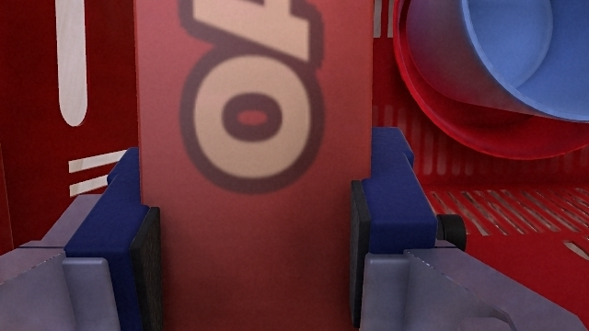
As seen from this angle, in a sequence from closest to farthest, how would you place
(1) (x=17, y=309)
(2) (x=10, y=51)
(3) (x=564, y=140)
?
(1) (x=17, y=309) → (2) (x=10, y=51) → (3) (x=564, y=140)

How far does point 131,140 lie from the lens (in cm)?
19.9

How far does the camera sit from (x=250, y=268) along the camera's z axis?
0.267 feet

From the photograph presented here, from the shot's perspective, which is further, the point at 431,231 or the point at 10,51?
the point at 10,51

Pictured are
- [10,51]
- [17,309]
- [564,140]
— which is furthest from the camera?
[564,140]

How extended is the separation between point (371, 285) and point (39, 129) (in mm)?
112

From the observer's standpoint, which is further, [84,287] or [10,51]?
[10,51]

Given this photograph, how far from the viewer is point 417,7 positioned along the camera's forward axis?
0.741ft

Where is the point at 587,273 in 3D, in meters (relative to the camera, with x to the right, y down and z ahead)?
(0.101, 0.037, 0.174)

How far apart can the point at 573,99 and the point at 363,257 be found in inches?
6.56

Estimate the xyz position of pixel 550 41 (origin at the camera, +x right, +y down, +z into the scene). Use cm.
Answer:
(13.0, -6.3, 25.6)

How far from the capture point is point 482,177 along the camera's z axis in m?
0.273

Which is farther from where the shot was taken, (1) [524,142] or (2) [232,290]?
(1) [524,142]

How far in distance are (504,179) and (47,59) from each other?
22.9 cm

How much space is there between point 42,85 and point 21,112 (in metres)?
0.012

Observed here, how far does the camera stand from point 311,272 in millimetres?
81

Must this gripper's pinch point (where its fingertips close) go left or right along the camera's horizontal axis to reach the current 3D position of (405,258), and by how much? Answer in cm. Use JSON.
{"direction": "right", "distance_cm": 2.2}

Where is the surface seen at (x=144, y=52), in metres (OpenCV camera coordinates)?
(-0.023, -0.017, 0.077)

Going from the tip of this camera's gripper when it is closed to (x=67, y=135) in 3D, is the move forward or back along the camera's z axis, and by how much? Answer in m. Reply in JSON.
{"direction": "forward", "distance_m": 0.050}

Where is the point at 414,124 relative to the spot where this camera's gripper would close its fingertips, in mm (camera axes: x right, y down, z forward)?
(70, -26, 163)

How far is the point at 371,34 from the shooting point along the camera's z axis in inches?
3.04

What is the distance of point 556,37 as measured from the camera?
0.252m

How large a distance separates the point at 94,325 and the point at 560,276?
0.157m

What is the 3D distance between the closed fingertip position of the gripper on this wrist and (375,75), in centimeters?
17.5

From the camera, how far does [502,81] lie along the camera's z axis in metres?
0.162

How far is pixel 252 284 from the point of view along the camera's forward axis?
0.082m
